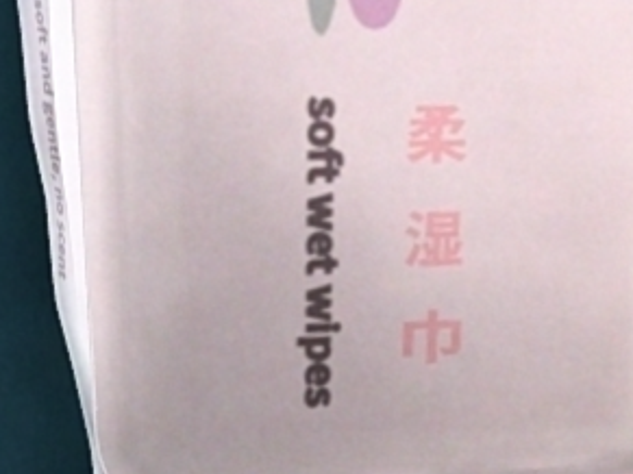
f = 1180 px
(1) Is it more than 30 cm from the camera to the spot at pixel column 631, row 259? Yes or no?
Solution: No.
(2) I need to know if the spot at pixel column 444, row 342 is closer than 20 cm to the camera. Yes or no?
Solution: Yes.
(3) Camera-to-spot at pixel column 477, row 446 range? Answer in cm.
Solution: 14
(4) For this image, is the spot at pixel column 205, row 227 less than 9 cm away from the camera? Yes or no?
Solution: No.
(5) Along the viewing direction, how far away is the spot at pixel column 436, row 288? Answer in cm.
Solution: 13
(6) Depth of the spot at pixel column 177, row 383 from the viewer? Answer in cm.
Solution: 13
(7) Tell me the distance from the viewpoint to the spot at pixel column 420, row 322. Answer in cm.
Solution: 13
